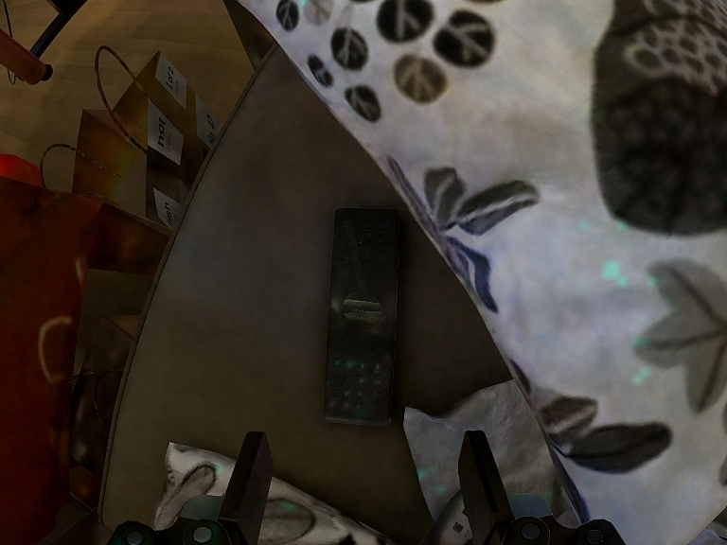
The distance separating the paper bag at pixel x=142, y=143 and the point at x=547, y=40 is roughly 70.0 centimeters.
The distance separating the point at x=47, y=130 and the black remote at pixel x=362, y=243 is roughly 128.4 centimeters.
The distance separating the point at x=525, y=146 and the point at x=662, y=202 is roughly 4.8 centimeters.
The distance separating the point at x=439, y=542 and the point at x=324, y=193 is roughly 29.5 centimeters.
